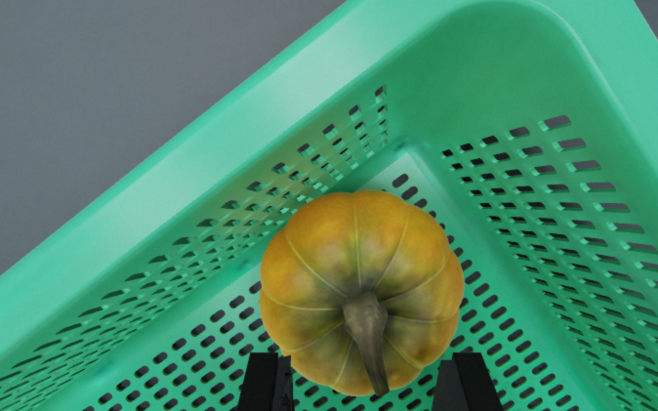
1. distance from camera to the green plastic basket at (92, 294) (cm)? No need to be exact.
about 10 cm
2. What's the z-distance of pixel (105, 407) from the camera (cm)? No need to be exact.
about 21 cm
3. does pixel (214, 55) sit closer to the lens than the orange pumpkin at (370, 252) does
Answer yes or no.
no
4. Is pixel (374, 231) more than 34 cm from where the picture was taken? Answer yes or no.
no
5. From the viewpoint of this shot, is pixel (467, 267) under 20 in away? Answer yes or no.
yes
